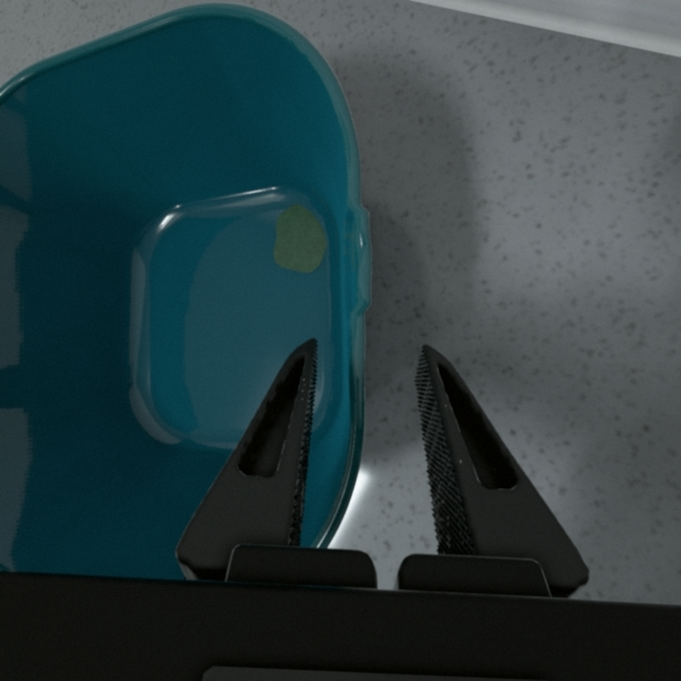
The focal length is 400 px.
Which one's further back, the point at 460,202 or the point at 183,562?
the point at 460,202

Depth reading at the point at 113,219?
24cm

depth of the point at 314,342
12cm

